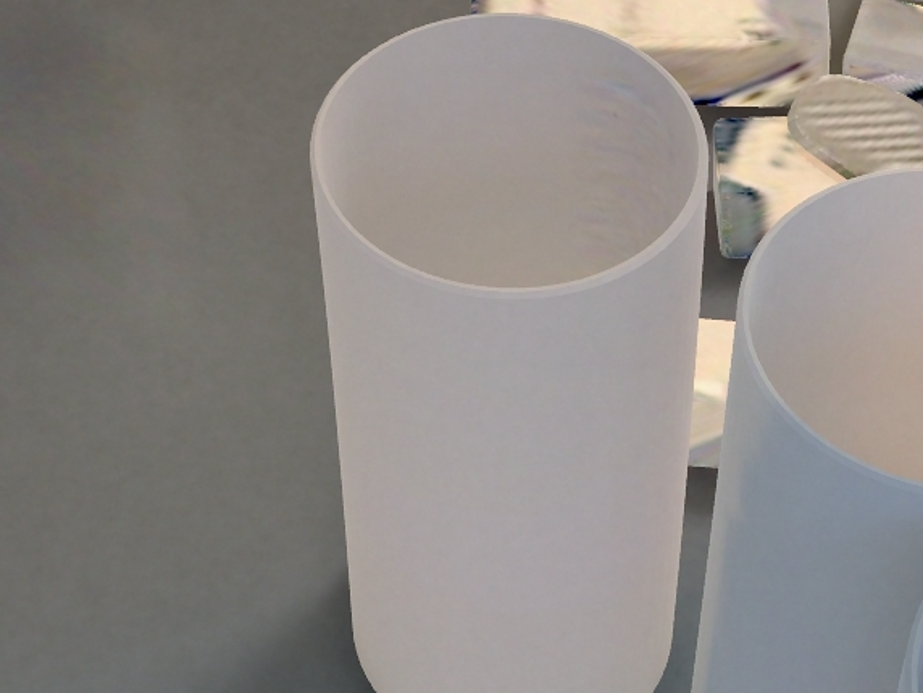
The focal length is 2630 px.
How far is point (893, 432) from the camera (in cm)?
59.6
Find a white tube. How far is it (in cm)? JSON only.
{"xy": [439, 257], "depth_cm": 61.5}
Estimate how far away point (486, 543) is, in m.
0.574
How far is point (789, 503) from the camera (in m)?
0.506
